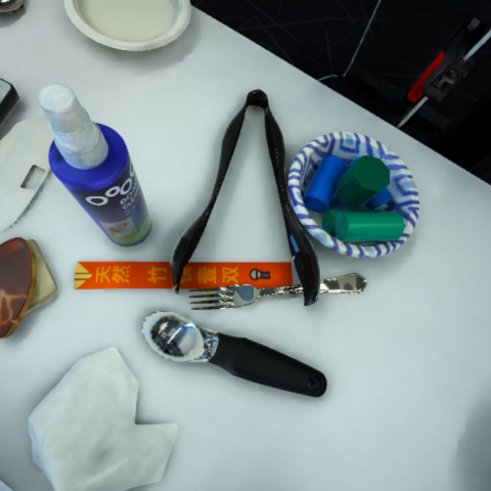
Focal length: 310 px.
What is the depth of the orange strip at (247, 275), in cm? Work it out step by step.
Real size ≈ 11.8 cm
Edges: (182, 275), (292, 275)
Apparent size = 292 - 182 = 110 px
Depth = focal length · real size / apparent size = 310 · 11.8 / 110 = 33.3 cm
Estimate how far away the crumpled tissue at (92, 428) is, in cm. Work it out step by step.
Real size ≈ 10.8 cm
Edges: (57, 384), (138, 485)
Apparent size = √((138 - 57)² + (485 - 384)²) = 129 px
Depth = focal length · real size / apparent size = 310 · 10.8 / 129 = 26.0 cm
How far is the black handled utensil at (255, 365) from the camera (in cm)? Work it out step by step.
Real size ≈ 18.3 cm
Edges: (142, 325), (326, 390)
Apparent size = √((326 - 142)² + (390 - 325)²) = 195 px
Depth = focal length · real size / apparent size = 310 · 18.3 / 195 = 29.1 cm
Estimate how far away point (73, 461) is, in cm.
22.1
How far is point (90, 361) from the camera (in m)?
0.290
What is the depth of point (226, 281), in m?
0.330
